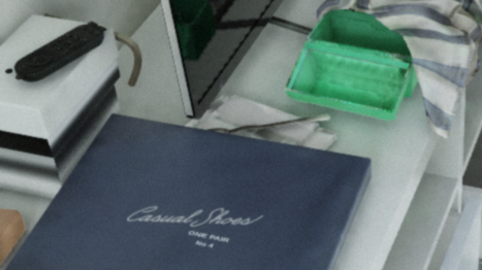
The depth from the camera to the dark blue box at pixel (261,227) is 104.8 cm.
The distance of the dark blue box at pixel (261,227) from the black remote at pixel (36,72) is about 28.6 cm.
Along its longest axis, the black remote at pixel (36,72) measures 11.6 cm.
